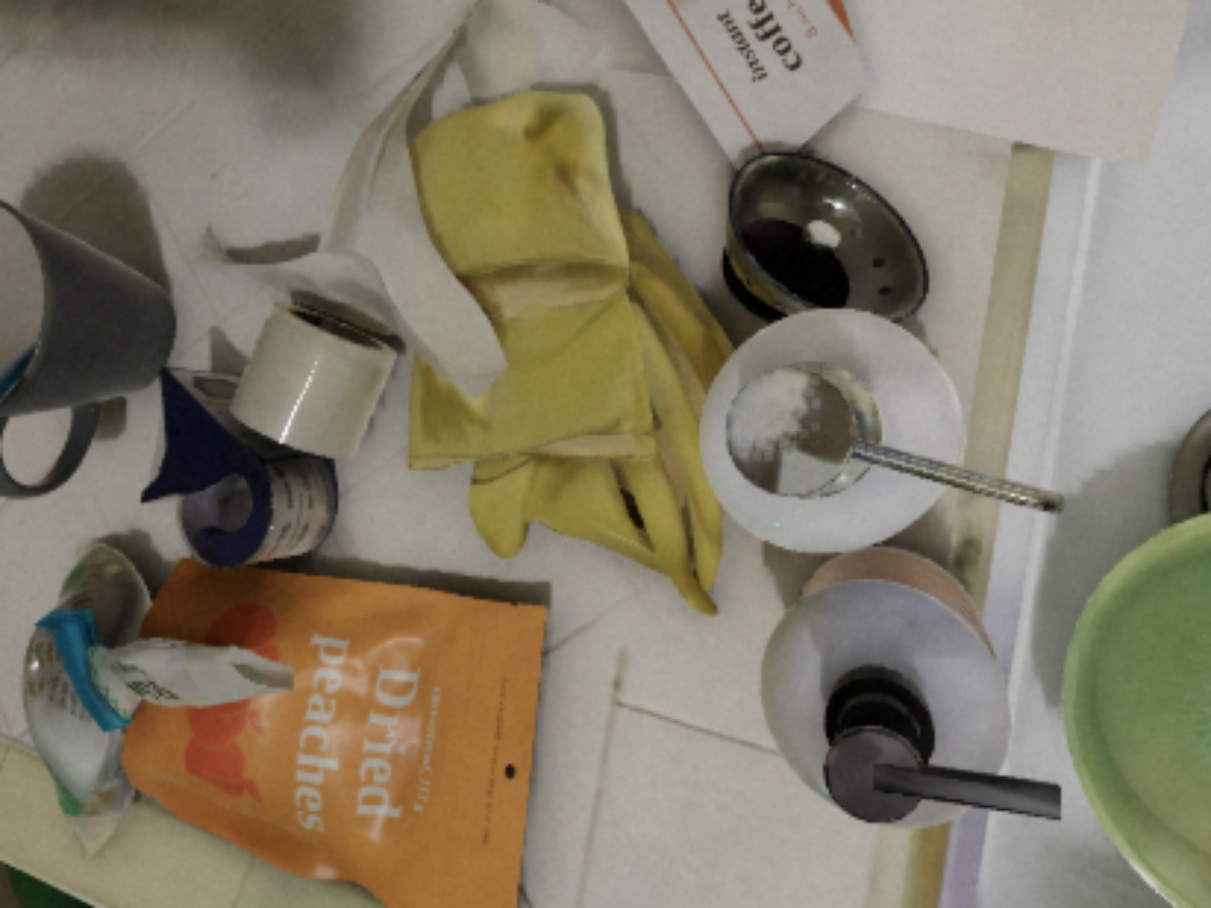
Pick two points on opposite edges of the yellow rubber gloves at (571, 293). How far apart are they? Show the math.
Real span ≈ 17.5 cm
Opposite edges: (571, 94), (571, 537)
Apparent span = 537 - 94 = 443 px
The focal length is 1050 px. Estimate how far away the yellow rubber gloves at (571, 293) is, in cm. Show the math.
Distance from the camera = focal length · real span / apparent span = 1050 · 17.5 / 443 = 41.5 cm
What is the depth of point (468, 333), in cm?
41.8
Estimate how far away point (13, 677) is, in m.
0.55
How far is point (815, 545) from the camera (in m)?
0.29
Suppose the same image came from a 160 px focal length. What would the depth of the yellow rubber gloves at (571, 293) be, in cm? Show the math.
Distance from the camera = focal length · real span / apparent span = 160 · 17.5 / 443 = 6.3 cm
